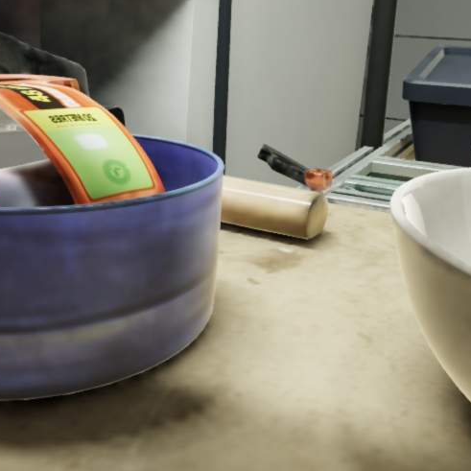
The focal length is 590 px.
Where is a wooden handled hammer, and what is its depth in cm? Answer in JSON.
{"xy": [272, 203], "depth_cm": 26.2}
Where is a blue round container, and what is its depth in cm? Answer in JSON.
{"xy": [10, 325], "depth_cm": 13.3}
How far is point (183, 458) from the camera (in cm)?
12.6
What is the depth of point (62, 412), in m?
0.139
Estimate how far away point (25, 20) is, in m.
1.745
